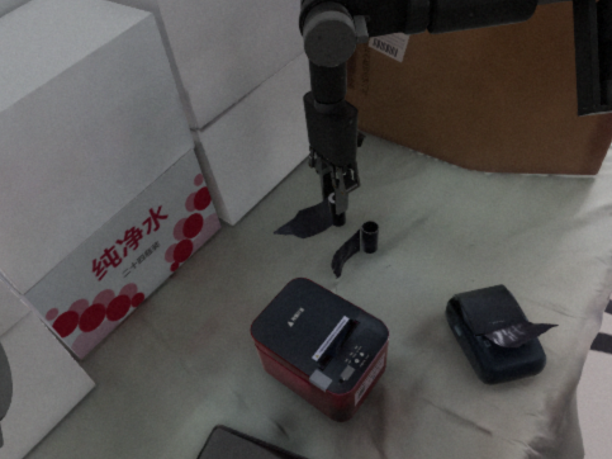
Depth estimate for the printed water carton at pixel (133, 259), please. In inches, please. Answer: 30.6 inches
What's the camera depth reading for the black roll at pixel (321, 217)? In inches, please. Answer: 33.7 inches
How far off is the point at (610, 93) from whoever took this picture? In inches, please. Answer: 22.0 inches
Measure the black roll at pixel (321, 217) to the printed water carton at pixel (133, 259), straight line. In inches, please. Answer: 12.5 inches
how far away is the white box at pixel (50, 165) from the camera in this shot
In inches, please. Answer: 23.1 inches
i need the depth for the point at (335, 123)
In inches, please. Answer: 26.7 inches
